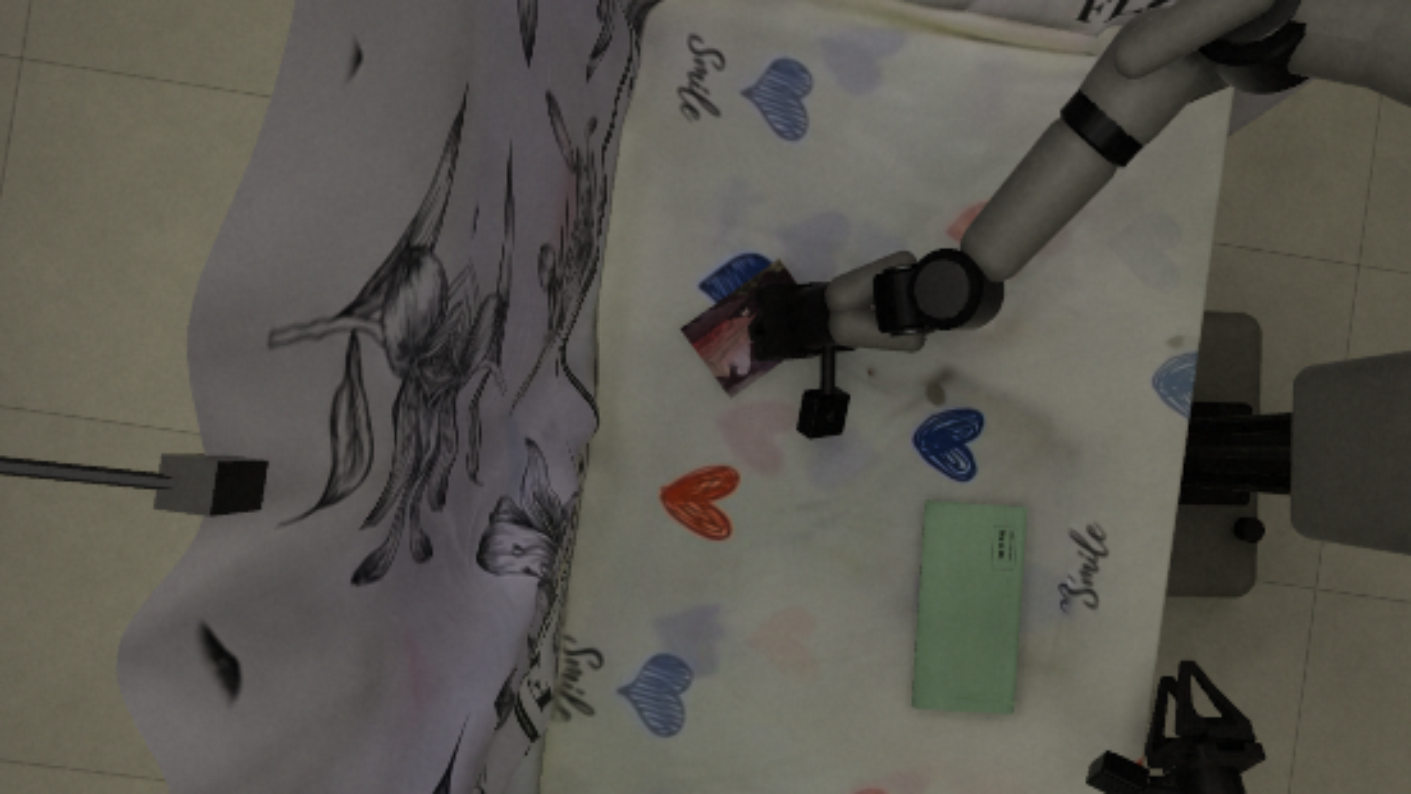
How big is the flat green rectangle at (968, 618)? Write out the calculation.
True span ≈ 21.4 cm
Opposite edges: (962, 711), (976, 504)
Span in pixels = √((976 - 962)² + (711 - 504)²) = 207 px
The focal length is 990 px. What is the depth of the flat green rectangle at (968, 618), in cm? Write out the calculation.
Depth = focal length × true span / span in pixels = 990 × 21.4 / 207 = 102.3 cm
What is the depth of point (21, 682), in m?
1.703
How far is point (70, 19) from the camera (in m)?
1.719
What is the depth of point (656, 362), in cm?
102.5
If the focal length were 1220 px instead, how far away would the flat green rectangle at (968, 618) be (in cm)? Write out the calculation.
Depth = focal length × true span / span in pixels = 1220 × 21.4 / 207 = 126.1 cm
